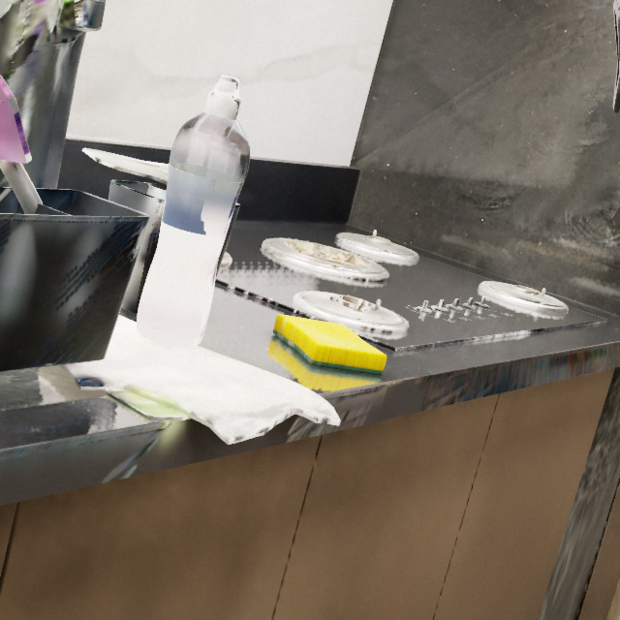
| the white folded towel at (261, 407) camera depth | 113 centimetres |
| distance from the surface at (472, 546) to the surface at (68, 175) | 72 centimetres |
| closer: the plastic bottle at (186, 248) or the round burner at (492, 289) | the plastic bottle |
